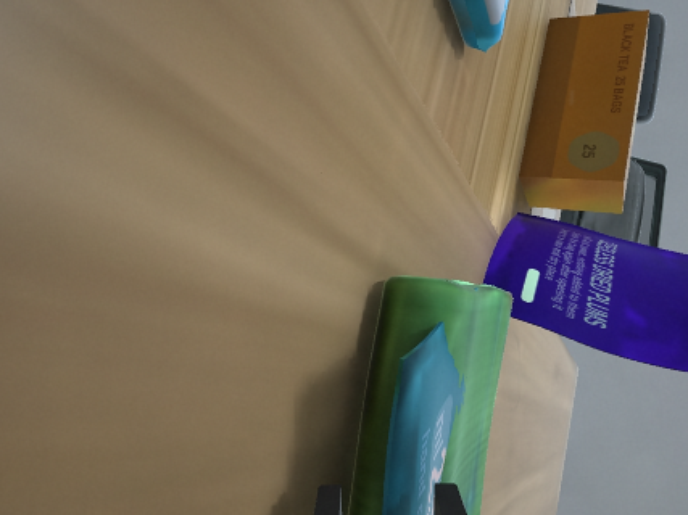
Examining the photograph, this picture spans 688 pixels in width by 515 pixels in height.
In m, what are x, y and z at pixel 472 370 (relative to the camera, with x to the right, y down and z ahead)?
(0.065, 0.057, 0.256)

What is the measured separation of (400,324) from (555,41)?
35.8 centimetres

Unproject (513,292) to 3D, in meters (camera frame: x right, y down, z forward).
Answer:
(0.118, 0.024, 0.354)

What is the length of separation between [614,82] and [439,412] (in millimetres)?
339

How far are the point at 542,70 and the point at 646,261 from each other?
18.4 cm

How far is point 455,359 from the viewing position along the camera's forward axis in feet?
0.704

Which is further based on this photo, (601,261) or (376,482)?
(601,261)

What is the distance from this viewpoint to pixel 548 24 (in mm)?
445

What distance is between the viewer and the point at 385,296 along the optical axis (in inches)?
8.18

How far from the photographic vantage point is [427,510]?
19.7 cm

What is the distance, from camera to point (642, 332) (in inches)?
12.89

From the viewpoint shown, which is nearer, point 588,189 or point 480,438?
point 480,438

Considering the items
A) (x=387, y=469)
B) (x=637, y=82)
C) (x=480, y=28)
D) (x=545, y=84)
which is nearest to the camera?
(x=387, y=469)

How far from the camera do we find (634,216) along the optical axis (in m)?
1.205

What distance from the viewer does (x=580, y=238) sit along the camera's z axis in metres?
0.391

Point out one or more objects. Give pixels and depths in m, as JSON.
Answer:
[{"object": "orange box", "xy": [579, 132], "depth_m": 0.404}, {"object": "teal sachet", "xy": [427, 420], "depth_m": 0.181}]

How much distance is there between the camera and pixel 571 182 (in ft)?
1.319

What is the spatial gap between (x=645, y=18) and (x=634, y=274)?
8.47 inches
